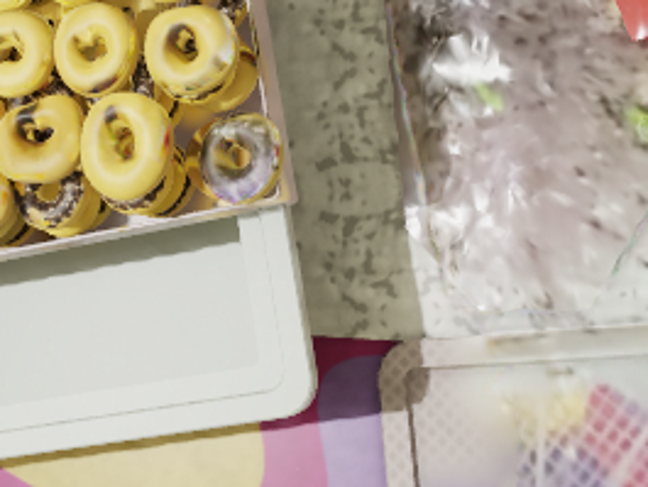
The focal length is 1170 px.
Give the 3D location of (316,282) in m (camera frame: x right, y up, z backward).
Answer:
(-0.008, -0.038, -1.179)

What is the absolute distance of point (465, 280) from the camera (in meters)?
1.14

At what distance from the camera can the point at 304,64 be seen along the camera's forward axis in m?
1.20

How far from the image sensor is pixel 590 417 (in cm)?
110.8

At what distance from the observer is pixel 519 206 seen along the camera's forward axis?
1.11 m

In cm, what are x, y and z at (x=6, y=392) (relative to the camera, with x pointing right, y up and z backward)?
(-33.9, -15.8, -124.8)

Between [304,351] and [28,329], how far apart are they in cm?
38.3

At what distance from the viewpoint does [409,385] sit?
1.15 meters

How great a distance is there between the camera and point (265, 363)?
102.4cm

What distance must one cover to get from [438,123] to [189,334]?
330mm

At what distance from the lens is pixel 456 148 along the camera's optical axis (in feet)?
3.75

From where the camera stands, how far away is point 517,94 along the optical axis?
112.2 cm

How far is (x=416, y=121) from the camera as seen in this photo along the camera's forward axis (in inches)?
45.63

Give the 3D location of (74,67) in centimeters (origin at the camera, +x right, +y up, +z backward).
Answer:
(-20.8, 14.6, -95.5)
